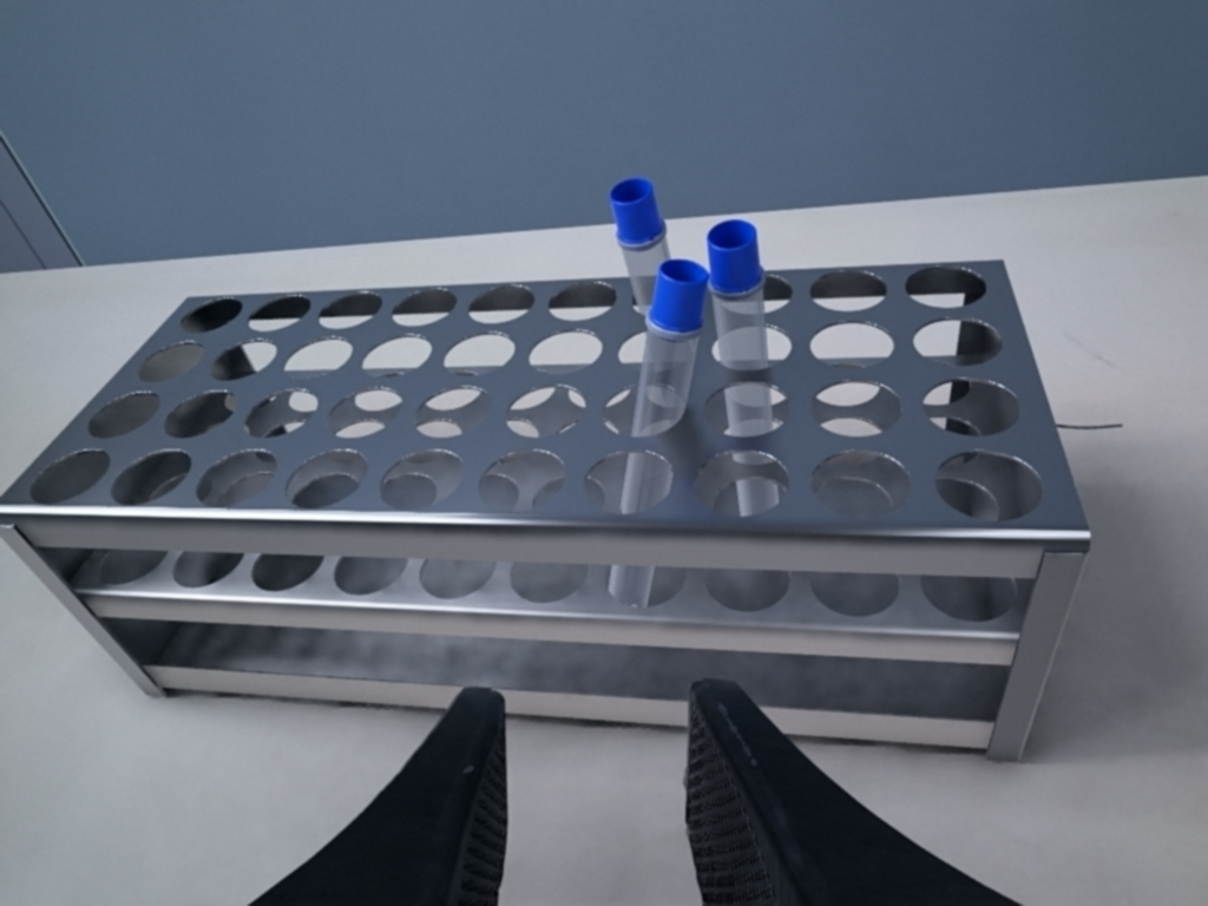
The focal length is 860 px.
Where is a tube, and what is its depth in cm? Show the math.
Position in the image: (748, 330)
Endpoints: (714, 319), (765, 317)
Size in the image = sqrt((765 - 714)**2 + (319 - 317)**2) = 51 px
Physical size ~ 1.3 cm
Distance from the camera = focal length * physical size / size in the image = 860 * 1.3 / 51 = 21.9 cm
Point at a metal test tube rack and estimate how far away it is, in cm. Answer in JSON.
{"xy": [374, 578], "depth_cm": 30.4}
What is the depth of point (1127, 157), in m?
0.696
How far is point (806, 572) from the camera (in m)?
0.216
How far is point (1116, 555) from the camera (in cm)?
26.9
